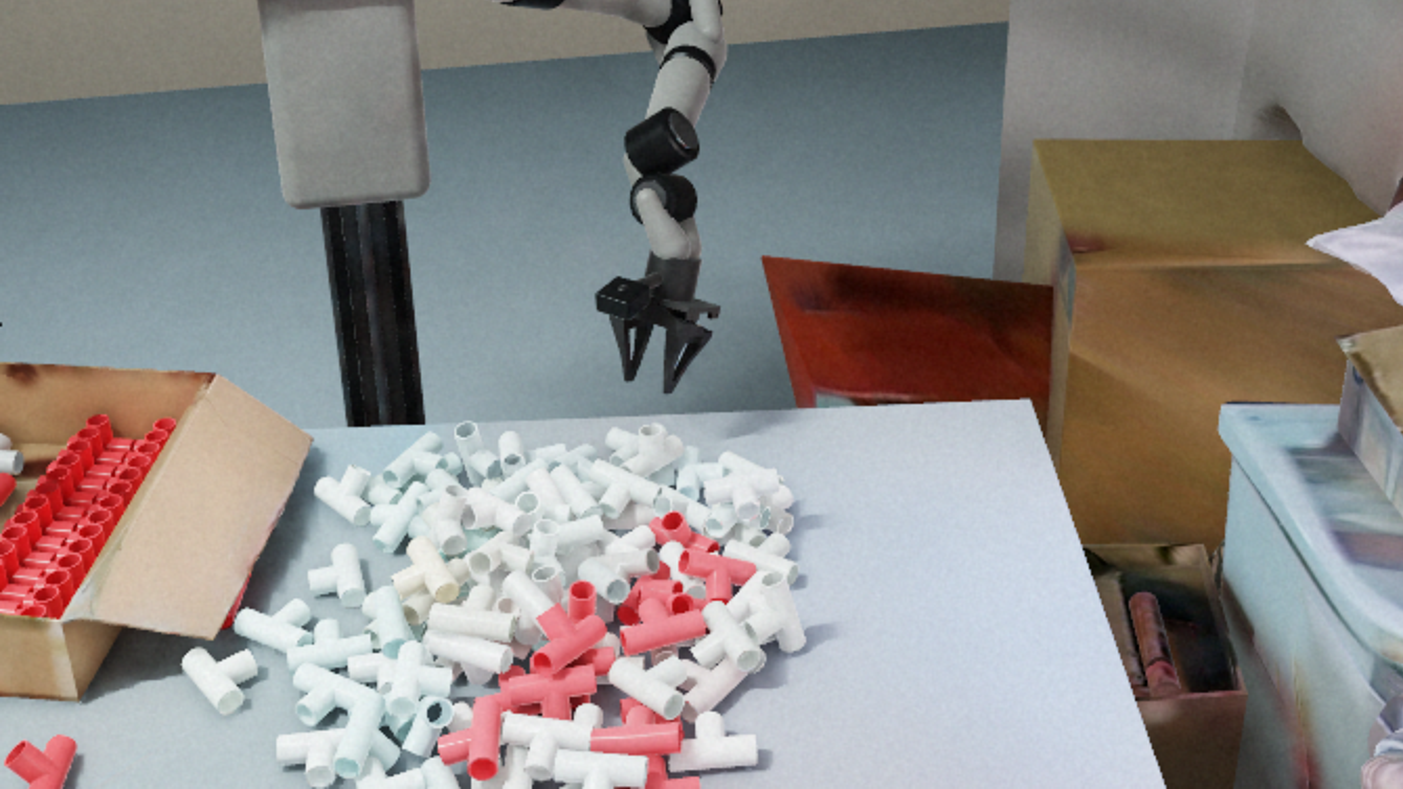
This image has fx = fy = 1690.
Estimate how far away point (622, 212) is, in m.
3.78
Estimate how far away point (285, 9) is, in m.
1.86
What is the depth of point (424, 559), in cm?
154.1
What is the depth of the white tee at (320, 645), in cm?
146.9
